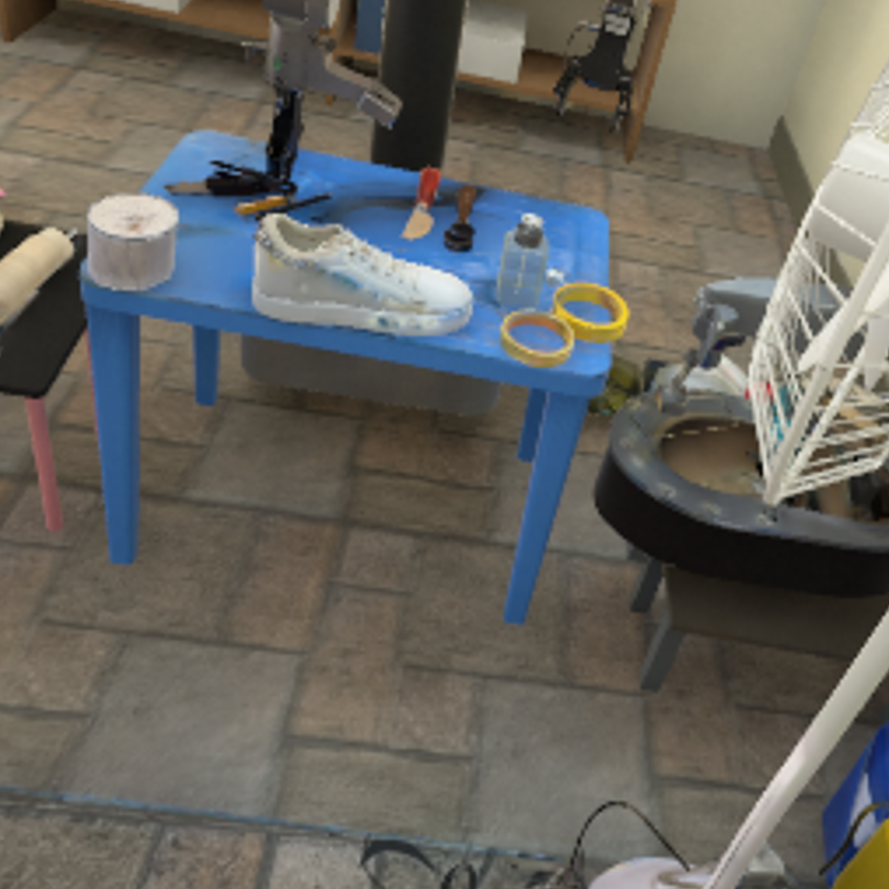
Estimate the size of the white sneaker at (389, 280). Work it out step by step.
True size ≈ 25.7 cm
Edge pixels: (255, 264), (471, 290)
Size in the image = sqrt((471 - 255)^2 + (290 - 264)^2) = 218 px
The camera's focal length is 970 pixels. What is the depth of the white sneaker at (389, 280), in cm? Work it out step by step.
Distance from the camera = focal length * true size / size in the image = 970 * 25.7 / 218 = 114.4 cm
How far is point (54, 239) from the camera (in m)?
1.393
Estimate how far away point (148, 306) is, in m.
1.145
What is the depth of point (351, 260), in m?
1.117
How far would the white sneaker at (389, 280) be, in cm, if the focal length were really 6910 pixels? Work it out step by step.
Distance from the camera = focal length * true size / size in the image = 6910 * 25.7 / 218 = 814.6 cm
